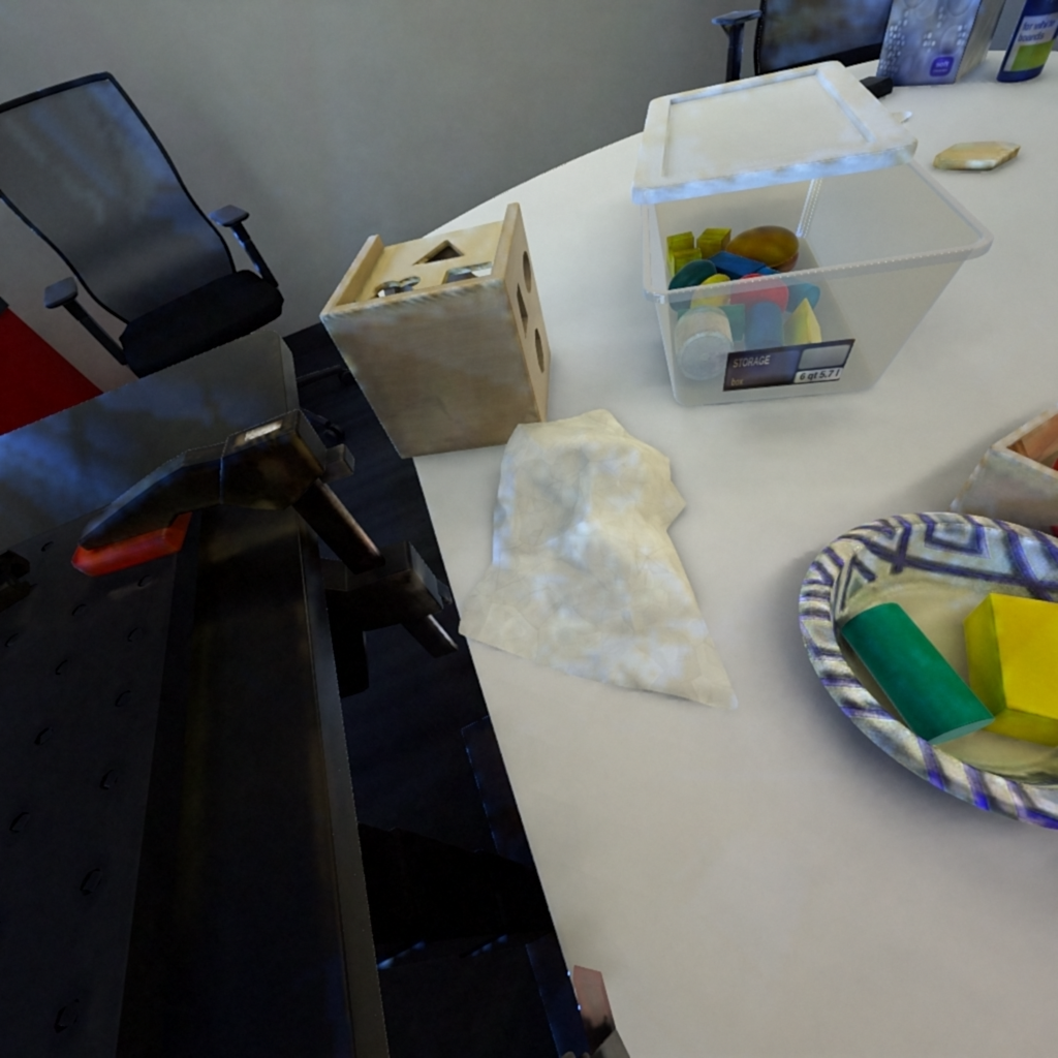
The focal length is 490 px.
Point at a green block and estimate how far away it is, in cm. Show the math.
Position in the image: (913, 678)
Opposite edges: (888, 697), (941, 654)
Apparent span = √((941 - 888)² + (697 - 654)²) = 68 px
Real span ≈ 3.1 cm
Distance = focal length × real span / apparent span = 490 × 3.1 / 68 = 22.3 cm
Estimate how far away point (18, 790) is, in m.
0.14
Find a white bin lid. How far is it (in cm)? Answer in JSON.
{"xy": [848, 133], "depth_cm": 40.5}
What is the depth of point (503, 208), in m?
0.83
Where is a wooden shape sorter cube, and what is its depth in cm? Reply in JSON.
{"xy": [459, 339], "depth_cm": 36.2}
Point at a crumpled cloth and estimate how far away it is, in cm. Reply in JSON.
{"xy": [574, 546], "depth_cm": 32.5}
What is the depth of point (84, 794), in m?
0.14
